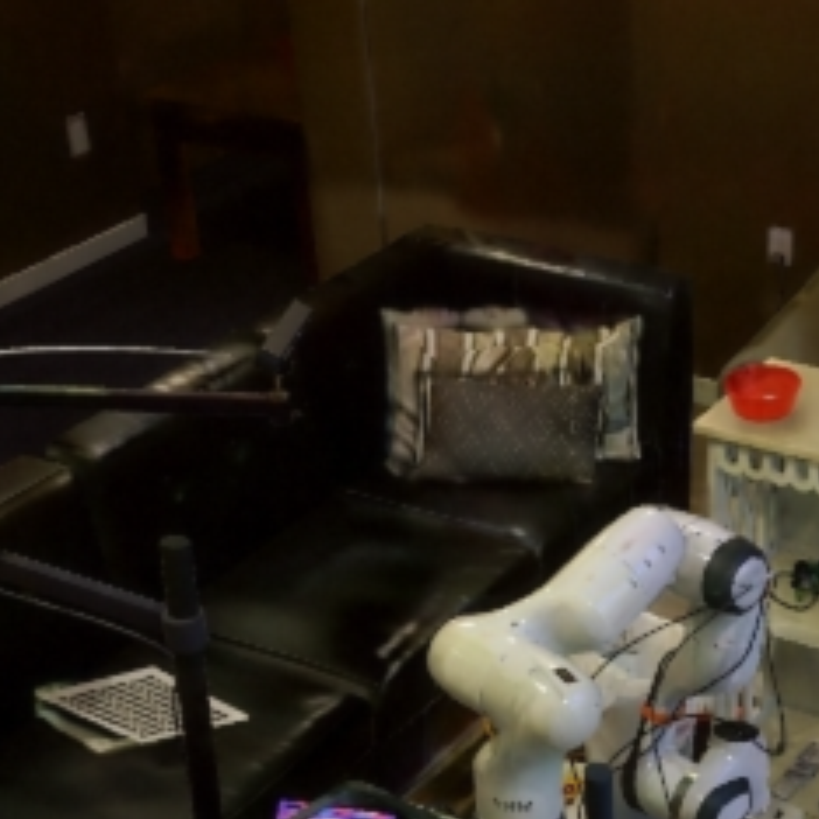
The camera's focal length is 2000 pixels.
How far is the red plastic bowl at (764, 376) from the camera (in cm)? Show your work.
Actual size: about 10.5 cm
Edge pixels: (728, 393), (797, 393)
Apparent size = 797 - 728 = 69 px
Distance from the camera = focal length * actual size / apparent size = 2000 * 10.5 / 69 = 304.3 cm
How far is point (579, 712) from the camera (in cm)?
236.9
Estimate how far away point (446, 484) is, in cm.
436.7
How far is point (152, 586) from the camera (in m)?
3.880
